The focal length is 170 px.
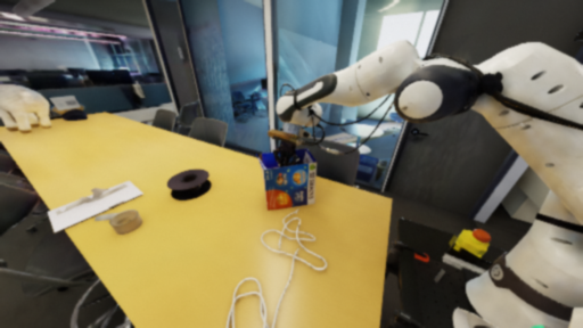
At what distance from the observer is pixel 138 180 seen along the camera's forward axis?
1.023 m

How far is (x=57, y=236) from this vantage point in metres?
0.952

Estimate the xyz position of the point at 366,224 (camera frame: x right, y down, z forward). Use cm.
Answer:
(32.5, 26.5, 75.4)

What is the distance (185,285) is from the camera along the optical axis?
53.6 cm

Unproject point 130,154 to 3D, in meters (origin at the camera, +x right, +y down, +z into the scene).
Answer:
(-1.232, -0.074, 1.324)

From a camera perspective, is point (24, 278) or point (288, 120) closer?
point (288, 120)

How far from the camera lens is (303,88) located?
0.530m

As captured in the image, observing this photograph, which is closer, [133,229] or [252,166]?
[133,229]

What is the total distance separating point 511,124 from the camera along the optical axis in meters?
0.286

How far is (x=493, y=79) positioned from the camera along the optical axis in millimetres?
261

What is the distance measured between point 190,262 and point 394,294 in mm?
1586

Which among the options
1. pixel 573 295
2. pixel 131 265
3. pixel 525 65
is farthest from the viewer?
pixel 131 265

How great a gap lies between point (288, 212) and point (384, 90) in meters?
0.614

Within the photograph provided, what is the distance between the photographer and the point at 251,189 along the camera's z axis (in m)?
0.961

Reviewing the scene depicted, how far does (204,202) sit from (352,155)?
850mm

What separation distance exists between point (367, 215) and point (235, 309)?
62.1 centimetres

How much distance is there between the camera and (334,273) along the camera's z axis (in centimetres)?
57.2
